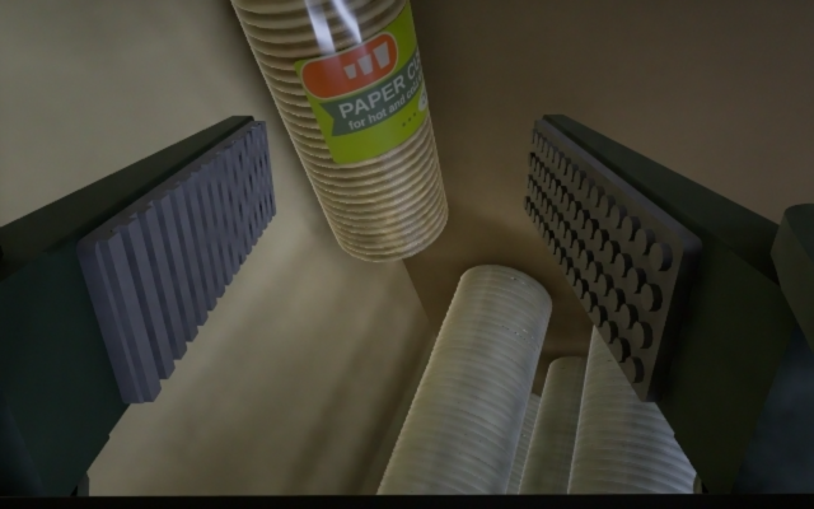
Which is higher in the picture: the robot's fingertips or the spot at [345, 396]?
The robot's fingertips
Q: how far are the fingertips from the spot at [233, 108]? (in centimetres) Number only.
8.7
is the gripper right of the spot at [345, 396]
Yes
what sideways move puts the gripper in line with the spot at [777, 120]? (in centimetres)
right 11.7
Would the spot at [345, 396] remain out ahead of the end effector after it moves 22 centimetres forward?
No
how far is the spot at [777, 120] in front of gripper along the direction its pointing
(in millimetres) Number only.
42
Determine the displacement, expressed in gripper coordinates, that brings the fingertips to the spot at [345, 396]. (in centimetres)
left 3.0, then down 14.8, then forward 9.0
